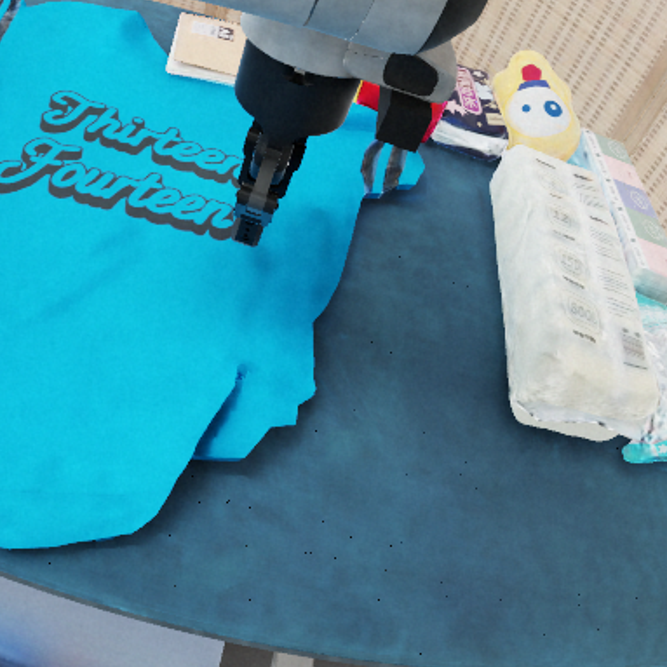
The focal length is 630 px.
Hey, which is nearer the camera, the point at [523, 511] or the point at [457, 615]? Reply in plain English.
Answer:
Going with the point at [457, 615].
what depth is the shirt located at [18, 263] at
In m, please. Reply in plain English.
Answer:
Estimated at 0.421 m.
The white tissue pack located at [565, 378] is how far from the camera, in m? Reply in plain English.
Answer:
The depth is 0.438 m.
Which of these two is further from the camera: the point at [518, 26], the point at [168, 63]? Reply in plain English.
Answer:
The point at [518, 26] is further away.
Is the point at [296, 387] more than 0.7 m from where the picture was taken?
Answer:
no
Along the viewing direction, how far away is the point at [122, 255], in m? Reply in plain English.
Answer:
Estimated at 0.461 m.
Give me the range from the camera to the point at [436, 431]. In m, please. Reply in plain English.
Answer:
I'd estimate 0.468 m.
